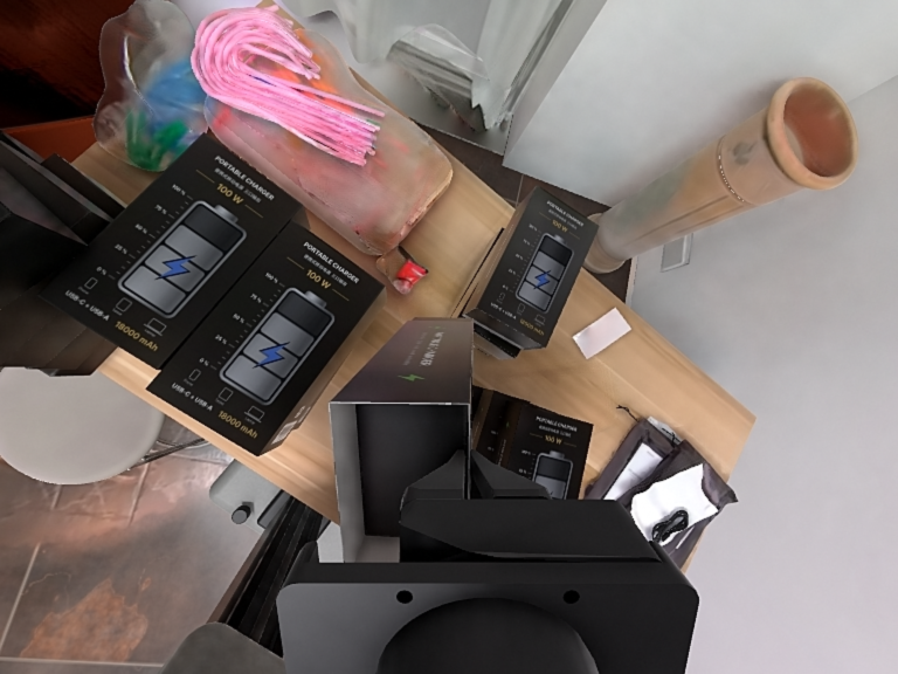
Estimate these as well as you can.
the black printed box @ (434, 364) along-axis offset from the jaw tips (cm): 1.9
the large black printed box @ (232, 389) vs point (574, 449) closer to fingers: large black printed box @ (232, 389)
sideways offset of point (7, 350) from fingertips (cm; positive means right): -38.5
in-plane offset from the tool axis to the black printed box @ (434, 364) (cm; positive means right and down): (-1.8, -4.9)
